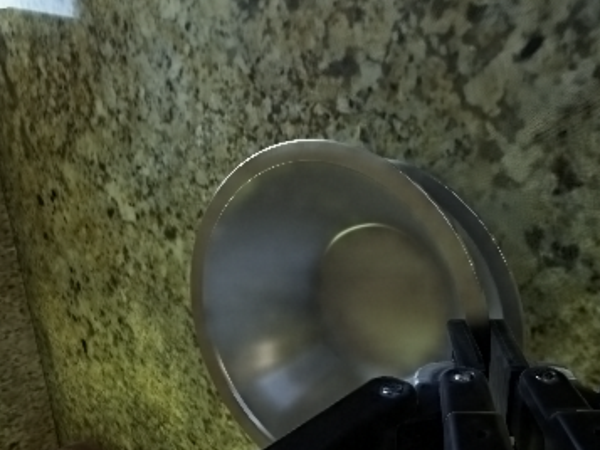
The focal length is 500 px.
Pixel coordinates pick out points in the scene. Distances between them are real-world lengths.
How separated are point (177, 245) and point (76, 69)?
16.0cm

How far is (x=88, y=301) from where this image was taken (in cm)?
52.4

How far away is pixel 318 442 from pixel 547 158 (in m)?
0.161

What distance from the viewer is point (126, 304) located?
474 mm

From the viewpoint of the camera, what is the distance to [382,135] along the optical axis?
10.09 inches

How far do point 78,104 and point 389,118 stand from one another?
29.7cm

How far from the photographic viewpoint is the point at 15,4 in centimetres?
49.5

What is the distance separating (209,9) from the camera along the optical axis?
331 millimetres

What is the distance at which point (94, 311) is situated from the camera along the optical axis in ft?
1.702

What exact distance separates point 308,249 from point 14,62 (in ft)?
1.284

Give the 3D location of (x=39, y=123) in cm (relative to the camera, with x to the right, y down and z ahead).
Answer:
(-20.8, -8.0, 51.2)

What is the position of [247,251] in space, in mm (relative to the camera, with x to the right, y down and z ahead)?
(-17, 14, 237)

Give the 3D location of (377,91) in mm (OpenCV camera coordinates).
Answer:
(45, -64, 255)

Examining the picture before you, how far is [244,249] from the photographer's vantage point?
236mm

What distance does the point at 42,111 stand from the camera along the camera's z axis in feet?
1.651

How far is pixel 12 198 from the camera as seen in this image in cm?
58.9
